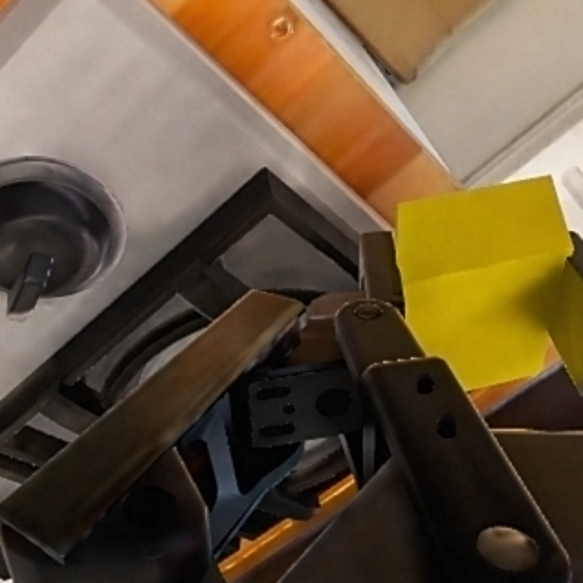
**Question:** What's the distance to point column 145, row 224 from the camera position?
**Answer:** about 214 millimetres

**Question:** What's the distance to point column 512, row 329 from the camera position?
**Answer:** about 159 millimetres

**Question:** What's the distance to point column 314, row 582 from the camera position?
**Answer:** about 77 millimetres

